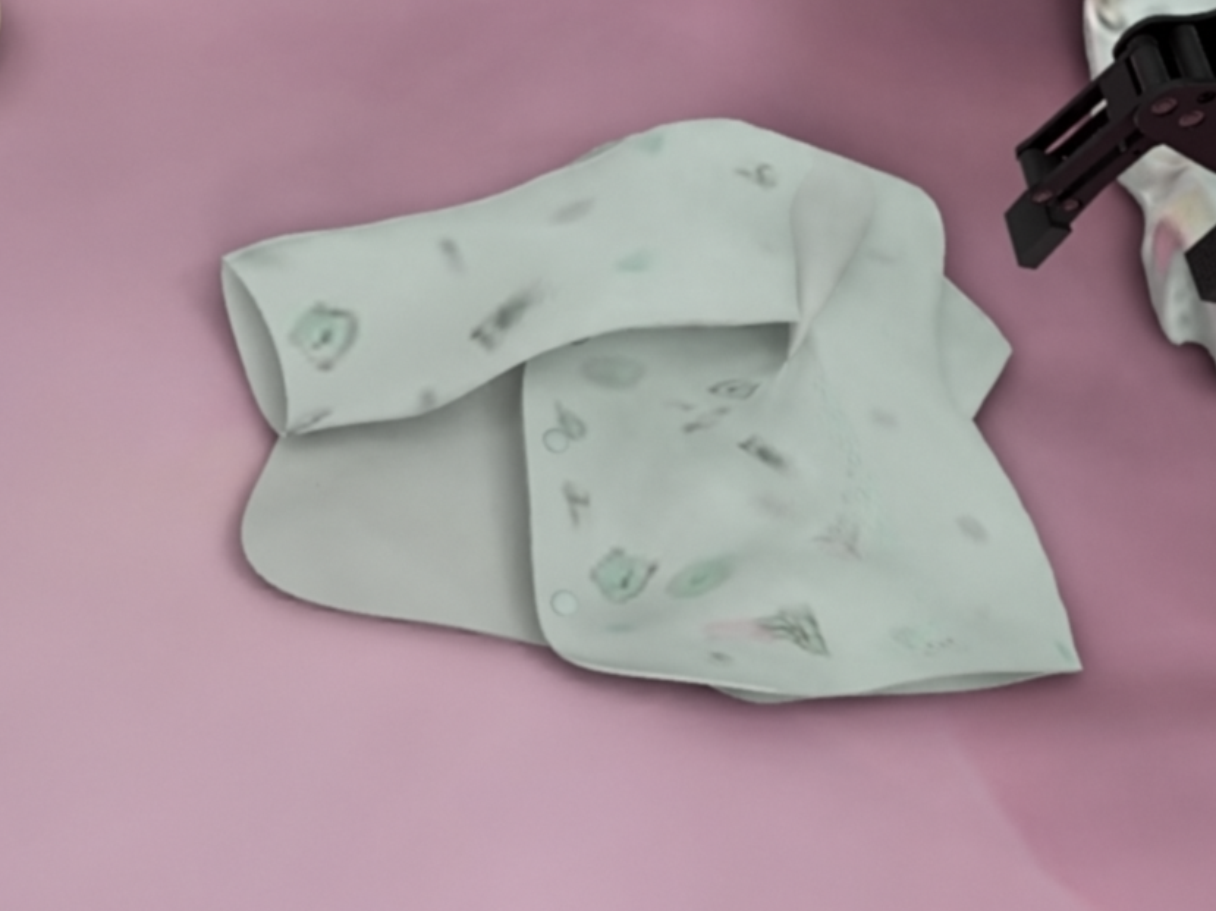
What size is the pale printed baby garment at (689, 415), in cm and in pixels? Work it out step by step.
Real span ≈ 22.6 cm
Endpoints: (274, 448), (988, 392)
Apparent span = sqrt((988 - 274)^2 + (448 - 392)^2) = 716 px
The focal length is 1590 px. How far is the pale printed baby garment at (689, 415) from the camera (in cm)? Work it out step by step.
Distance from the camera = focal length * real span / apparent span = 1590 * 22.6 / 716 = 50.2 cm
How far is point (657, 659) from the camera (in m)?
0.453
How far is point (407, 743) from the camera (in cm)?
45.1
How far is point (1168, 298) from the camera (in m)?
0.525
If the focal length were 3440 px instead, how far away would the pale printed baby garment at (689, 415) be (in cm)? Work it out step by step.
Distance from the camera = focal length * real span / apparent span = 3440 * 22.6 / 716 = 108.6 cm
